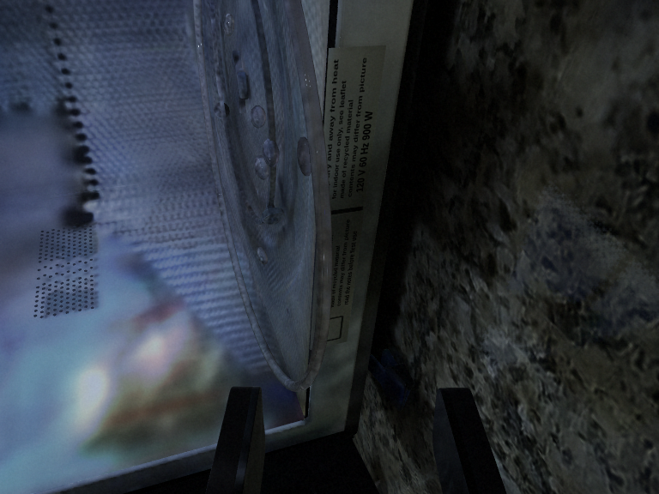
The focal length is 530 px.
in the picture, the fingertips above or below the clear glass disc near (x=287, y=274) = Below.
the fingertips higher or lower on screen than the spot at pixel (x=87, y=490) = Higher.
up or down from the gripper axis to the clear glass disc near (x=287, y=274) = Down.
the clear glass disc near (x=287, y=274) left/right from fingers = Left: 27 mm.
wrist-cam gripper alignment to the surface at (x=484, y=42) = Right: 50 mm; up: 74 mm.
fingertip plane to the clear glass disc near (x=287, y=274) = 135 mm.
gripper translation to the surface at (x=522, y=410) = Right: 70 mm; down: 55 mm; forward: 53 mm.
